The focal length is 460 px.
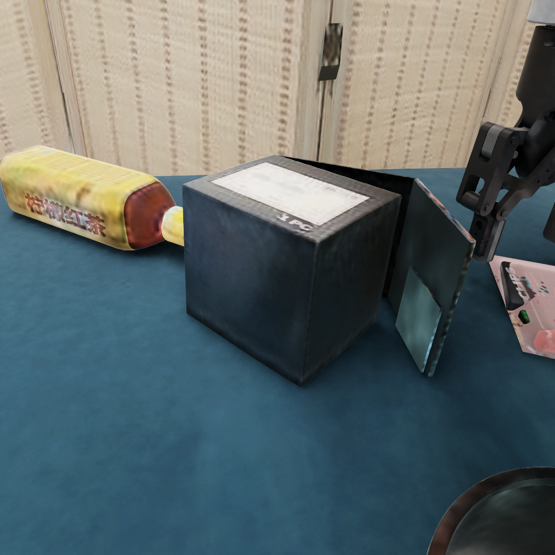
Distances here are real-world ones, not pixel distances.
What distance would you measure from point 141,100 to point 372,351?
0.552 meters

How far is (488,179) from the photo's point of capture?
31.2 centimetres

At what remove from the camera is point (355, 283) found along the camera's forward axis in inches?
10.66

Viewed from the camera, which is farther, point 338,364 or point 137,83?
point 137,83

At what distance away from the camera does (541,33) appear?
296 millimetres

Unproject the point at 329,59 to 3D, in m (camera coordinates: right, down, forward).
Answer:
(0.058, -0.246, 0.518)

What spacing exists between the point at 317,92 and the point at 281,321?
1.308ft

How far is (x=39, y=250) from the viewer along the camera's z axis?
0.387 m

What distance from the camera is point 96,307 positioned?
0.326 metres

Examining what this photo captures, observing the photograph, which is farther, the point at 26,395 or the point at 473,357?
the point at 473,357

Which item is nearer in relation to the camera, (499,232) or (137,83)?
(499,232)

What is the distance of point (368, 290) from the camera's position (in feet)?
0.954

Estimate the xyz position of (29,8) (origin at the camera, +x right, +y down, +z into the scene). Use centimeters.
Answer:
(-35.0, -38.0, 64.7)

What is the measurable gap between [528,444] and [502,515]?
137mm

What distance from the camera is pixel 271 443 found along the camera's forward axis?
0.780ft

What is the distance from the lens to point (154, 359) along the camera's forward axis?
0.285 m
